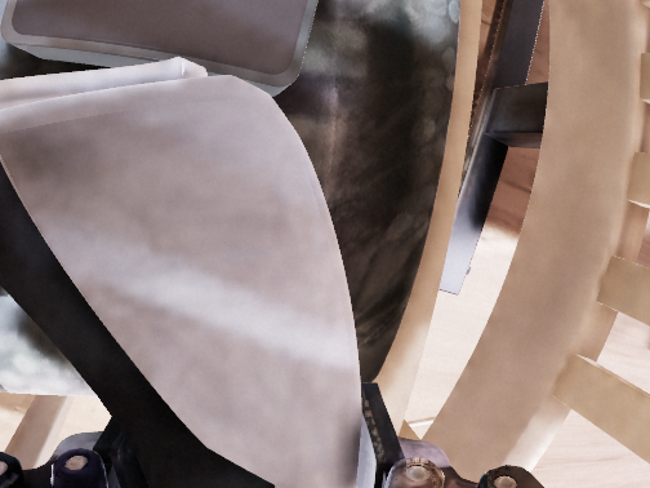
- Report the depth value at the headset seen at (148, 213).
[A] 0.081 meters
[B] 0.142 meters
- A
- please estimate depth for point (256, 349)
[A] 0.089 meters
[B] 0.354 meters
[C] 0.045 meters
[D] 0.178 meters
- A
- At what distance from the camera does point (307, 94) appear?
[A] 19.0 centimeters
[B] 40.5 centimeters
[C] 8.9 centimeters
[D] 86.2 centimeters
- A
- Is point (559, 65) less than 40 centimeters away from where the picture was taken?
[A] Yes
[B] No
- A
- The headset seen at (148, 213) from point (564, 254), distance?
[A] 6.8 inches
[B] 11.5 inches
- A
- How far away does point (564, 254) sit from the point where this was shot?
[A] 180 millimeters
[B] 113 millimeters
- A
